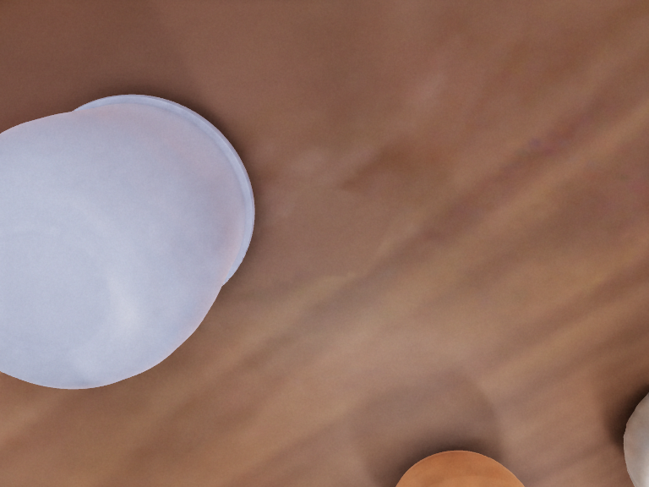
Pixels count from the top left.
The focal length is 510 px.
Q: Estimate how far from the lens the pale lavender cup seen at <86, 205> is. Answer in mm. Tell me briefly.
A: 71 mm from the camera.
Q: For this image, determine the depth of the spot at <271, 315>. Answer in mm. Answer in a sentence.
A: I'd estimate 132 mm.
Q: The spot at <51, 155> is how far from the camera, in mm? Tell me briefly.
A: Estimated at 72 mm.
Q: What depth would a depth sensor at the camera report for the spot at <577, 7>, in mm? Answer in a sentence.
A: It's about 112 mm away.
Q: From the camera's viewpoint, is the spot at <318, 453> closer in than the spot at <376, 217>? (yes/no)
A: no
